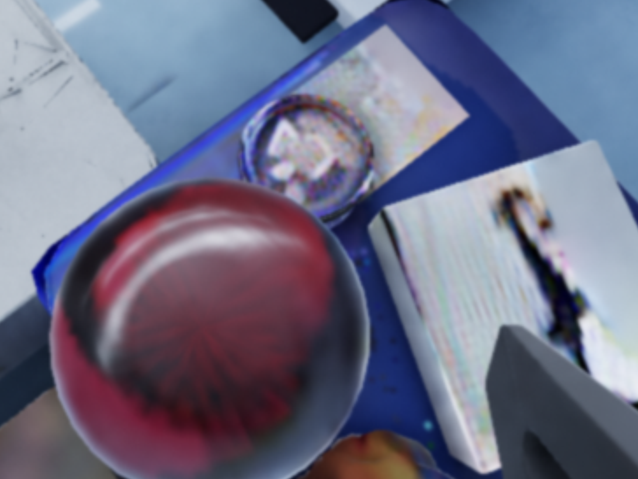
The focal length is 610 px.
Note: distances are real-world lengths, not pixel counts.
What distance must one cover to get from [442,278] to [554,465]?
0.643 feet

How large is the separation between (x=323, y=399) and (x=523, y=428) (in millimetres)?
42

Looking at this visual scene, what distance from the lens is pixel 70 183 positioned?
57.6 centimetres

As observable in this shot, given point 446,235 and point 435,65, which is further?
point 435,65

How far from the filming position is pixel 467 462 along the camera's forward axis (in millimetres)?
285

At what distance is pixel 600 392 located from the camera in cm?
7.6

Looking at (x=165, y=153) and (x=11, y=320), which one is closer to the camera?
(x=11, y=320)

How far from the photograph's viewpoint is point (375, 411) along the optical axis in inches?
12.43

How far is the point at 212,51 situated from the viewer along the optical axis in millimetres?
884

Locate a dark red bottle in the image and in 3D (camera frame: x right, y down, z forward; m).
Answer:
(219, 325), at (-0.019, 0.016, 0.117)

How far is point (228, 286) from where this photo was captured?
0.12m

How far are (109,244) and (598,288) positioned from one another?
23.5cm

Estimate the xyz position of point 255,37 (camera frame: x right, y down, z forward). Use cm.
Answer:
(-9.6, -30.0, 89.2)

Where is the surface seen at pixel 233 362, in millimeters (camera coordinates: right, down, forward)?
(-16, 23, 117)

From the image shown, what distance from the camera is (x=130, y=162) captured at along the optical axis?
58.5 cm

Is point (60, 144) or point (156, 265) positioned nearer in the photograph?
point (156, 265)

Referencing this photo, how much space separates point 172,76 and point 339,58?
23.15 inches

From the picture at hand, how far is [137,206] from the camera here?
127 millimetres
